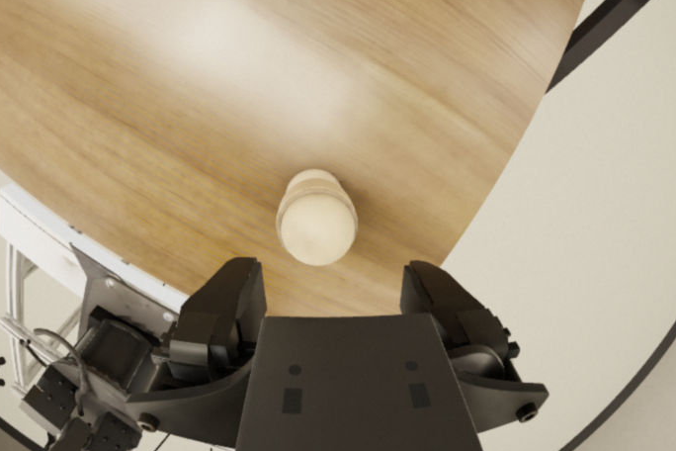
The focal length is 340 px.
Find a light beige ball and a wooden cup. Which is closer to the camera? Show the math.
Light beige ball: at (325, 227), depth ≈ 16.8 cm
Wooden cup: at (322, 185), depth ≈ 18.9 cm
Compare the depths: 16.8 < 18.9
Answer: light beige ball
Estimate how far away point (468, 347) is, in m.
0.06
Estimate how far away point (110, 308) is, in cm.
27.3
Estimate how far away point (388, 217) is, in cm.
25.1
